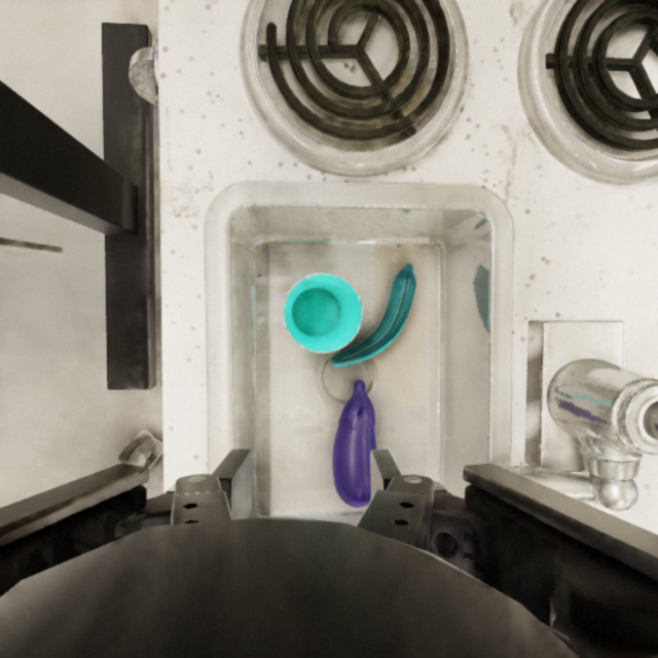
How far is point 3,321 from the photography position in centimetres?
79.2

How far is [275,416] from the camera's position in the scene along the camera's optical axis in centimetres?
34.5

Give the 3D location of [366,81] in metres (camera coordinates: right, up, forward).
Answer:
(0.022, 0.143, 0.268)

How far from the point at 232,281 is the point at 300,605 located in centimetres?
25.9

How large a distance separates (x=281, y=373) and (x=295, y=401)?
0.077ft

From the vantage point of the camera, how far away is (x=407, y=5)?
10.14 inches

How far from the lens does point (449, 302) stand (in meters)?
0.340

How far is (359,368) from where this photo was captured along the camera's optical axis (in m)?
0.349

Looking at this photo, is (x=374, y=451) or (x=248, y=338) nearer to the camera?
(x=374, y=451)

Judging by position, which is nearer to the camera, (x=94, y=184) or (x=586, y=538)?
(x=586, y=538)

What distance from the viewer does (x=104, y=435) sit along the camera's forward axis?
0.815 metres

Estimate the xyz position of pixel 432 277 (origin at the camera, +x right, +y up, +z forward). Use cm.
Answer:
(7.8, 3.9, 35.1)

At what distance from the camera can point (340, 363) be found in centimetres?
33.6

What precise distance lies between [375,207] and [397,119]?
0.163 ft

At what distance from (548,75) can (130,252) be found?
64.8cm

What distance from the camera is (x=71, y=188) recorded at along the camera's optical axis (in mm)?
520

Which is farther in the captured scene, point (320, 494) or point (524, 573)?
point (320, 494)

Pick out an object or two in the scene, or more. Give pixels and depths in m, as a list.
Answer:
- dark teal curved toy (408, 286): 0.332 m
- purple toy eggplant (354, 482): 0.320 m
- turquoise cup (322, 313): 0.341 m
